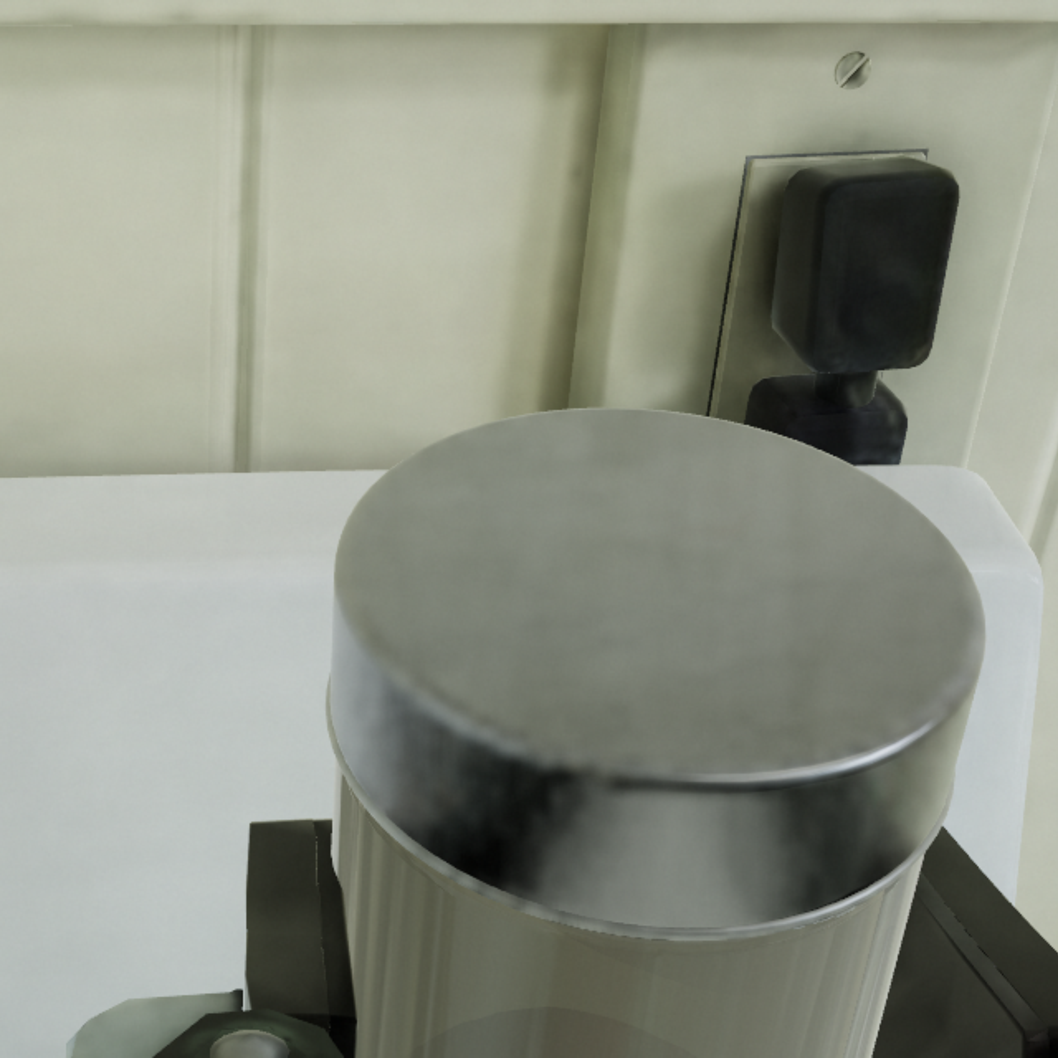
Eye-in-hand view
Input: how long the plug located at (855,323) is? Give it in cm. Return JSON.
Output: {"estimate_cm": 4.3}
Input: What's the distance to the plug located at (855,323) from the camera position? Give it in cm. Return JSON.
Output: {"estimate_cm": 34.0}
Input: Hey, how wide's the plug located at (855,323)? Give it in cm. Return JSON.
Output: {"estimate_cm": 2.8}
